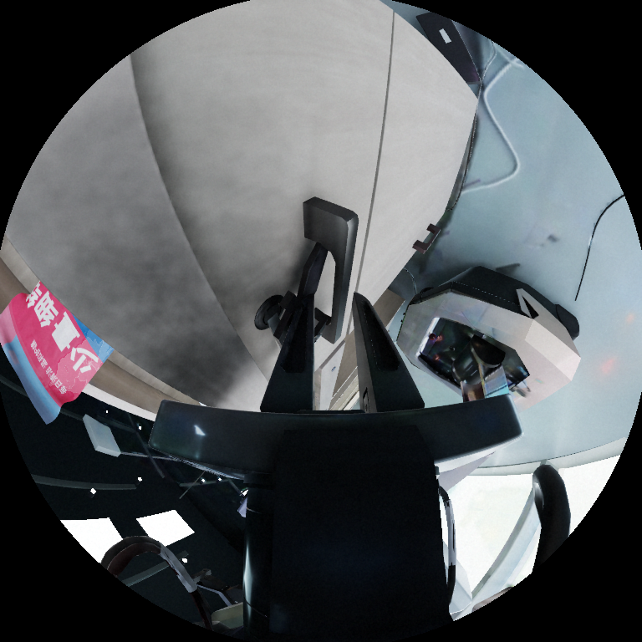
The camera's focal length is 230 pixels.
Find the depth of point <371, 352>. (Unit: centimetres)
8.3
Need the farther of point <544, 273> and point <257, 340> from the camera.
point <544, 273>
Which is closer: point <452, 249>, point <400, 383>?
point <400, 383>
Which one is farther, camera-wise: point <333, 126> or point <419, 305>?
point <419, 305>
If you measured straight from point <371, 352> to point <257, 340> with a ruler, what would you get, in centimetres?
7.0
